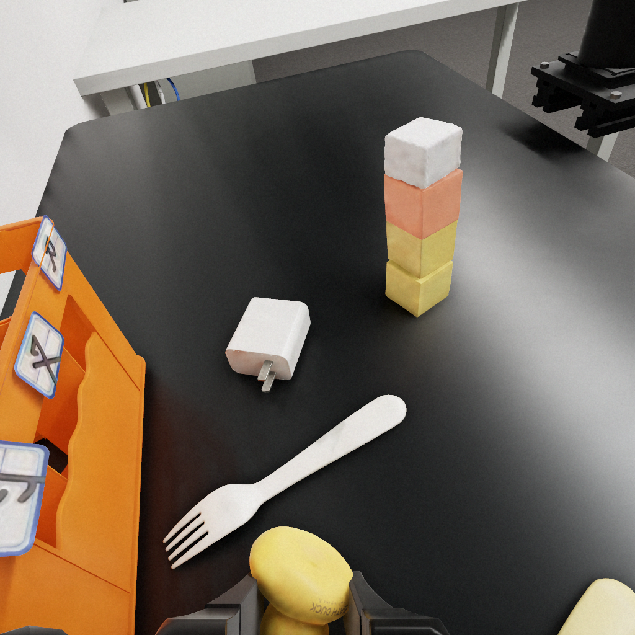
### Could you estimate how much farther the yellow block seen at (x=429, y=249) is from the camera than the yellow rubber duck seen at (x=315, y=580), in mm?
127mm

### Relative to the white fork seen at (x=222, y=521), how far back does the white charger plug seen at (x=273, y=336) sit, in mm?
63mm

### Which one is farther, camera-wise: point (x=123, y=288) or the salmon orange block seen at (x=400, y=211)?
Point (x=123, y=288)

